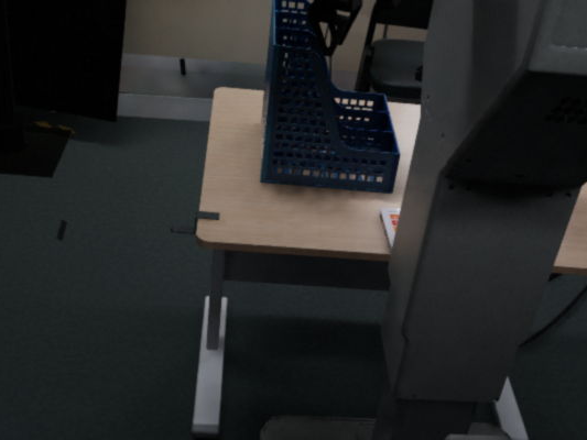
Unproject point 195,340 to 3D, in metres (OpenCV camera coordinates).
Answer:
(-0.251, 0.309, 2.128)

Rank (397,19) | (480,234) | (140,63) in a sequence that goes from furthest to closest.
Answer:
(140,63), (397,19), (480,234)

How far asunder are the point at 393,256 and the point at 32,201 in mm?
1630

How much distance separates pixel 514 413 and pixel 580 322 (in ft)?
1.602

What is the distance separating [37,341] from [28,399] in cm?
19.3

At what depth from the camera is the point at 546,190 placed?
3.356 ft

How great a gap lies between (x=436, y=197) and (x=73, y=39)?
190.9 centimetres

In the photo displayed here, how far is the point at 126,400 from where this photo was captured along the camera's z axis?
1.938 m

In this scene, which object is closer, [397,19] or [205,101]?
[397,19]

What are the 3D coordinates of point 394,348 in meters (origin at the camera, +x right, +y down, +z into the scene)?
(0.151, 0.191, 1.232)

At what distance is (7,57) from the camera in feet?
8.548

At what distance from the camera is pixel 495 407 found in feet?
6.593

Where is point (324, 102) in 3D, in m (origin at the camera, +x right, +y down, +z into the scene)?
(0.055, -0.210, 1.485)

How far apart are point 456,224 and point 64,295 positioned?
1.440 meters

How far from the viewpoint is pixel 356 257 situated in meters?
1.436

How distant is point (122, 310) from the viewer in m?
2.192

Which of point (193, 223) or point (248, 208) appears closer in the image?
point (248, 208)

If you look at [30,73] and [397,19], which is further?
[30,73]

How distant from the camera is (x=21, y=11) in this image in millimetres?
2608

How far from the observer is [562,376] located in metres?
2.158

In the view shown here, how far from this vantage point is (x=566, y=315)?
2.373 meters

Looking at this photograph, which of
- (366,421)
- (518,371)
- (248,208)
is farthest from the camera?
(518,371)

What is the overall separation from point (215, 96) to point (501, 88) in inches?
44.67
